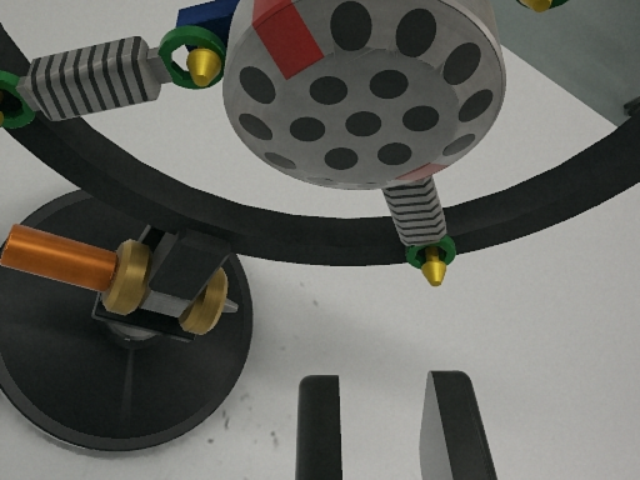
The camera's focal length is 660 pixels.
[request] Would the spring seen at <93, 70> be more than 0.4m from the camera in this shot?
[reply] no
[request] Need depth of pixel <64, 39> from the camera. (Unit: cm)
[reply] about 35.8cm
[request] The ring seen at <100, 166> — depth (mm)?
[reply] about 210mm
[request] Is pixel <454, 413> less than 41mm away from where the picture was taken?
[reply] no
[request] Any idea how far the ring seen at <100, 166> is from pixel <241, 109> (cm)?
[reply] about 8.3cm
